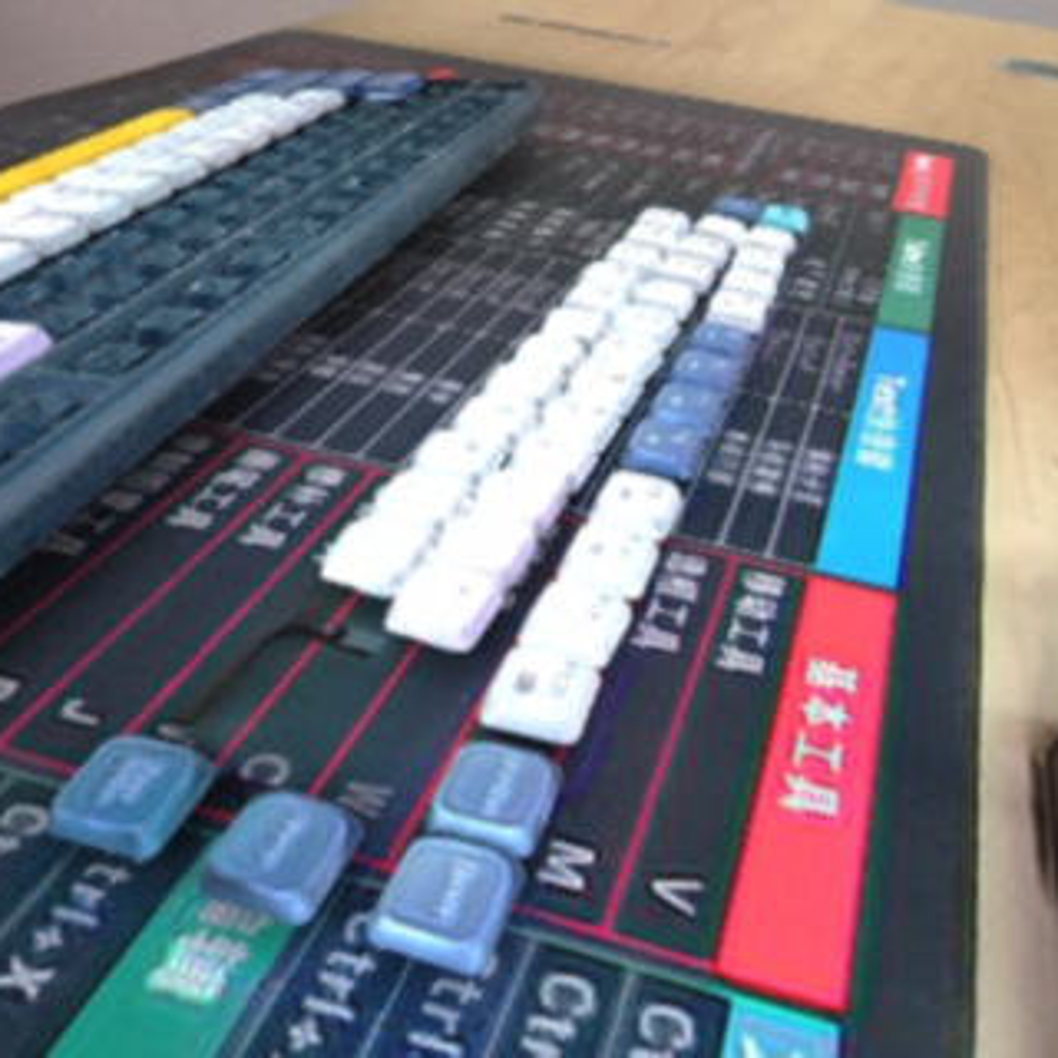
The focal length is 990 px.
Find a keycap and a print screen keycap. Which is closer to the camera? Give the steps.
Keycap: pixel (656, 332), depth ~ 27.6 cm
Print screen keycap: pixel (497, 791), depth ~ 14.8 cm
Compare the depths: 14.8 < 27.6
Closer to the camera: print screen keycap
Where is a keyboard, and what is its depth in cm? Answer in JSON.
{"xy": [163, 295], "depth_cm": 23.2}
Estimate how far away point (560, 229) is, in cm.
36.1
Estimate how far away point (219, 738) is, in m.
0.165
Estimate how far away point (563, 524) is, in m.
0.221
